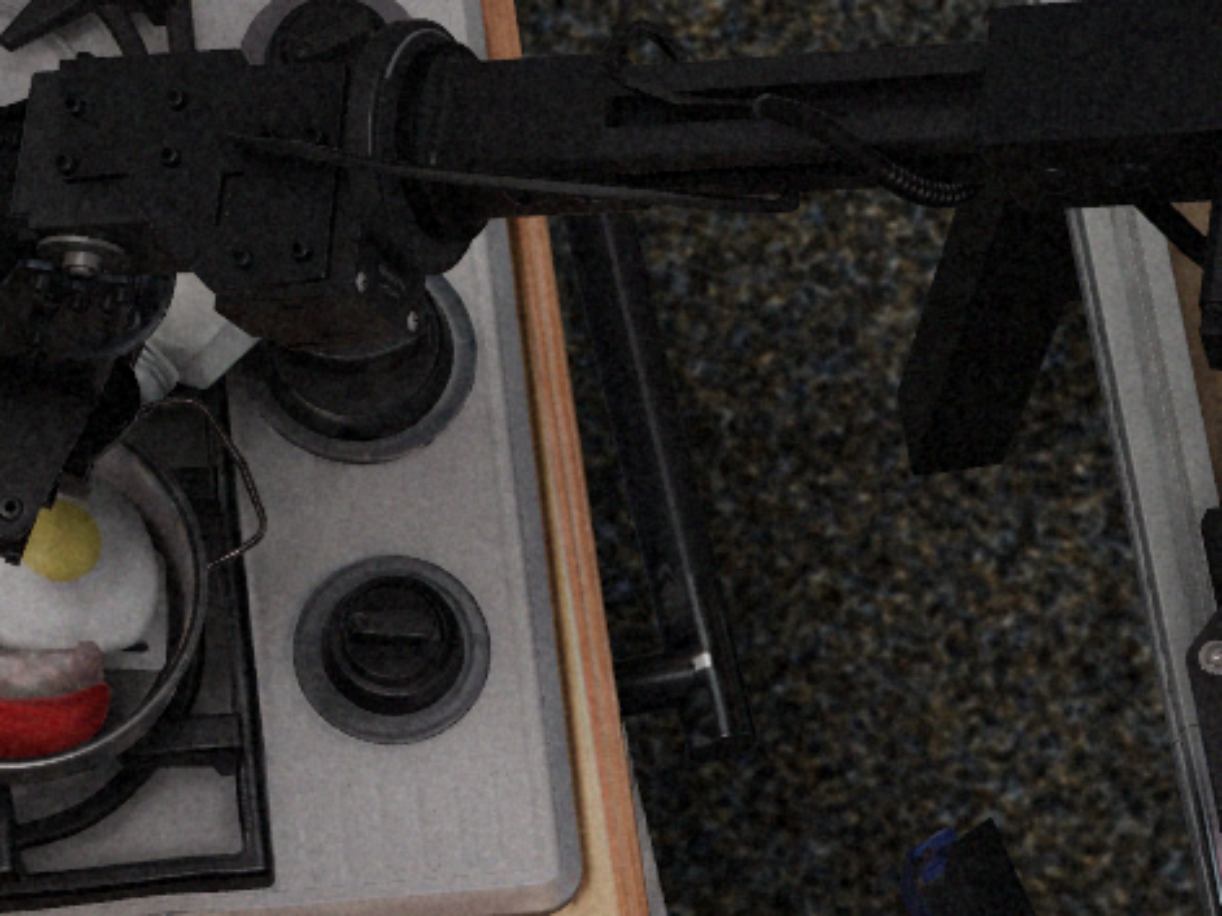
Query: How broad is the black stove knob located at <416, 655>? Tell me briefly.
Result: About 4 centimeters, judging by the image.
Query: What's the z-distance of the black stove knob located at <416, 655> from the camera? Tell me briefly.
Result: Roughly 119 centimeters from the viewpoint.
Query: Checking: how far is the oven door located at <670, 509> from my camera right now? Tell me briefly.
Result: 128 centimeters, roughly.
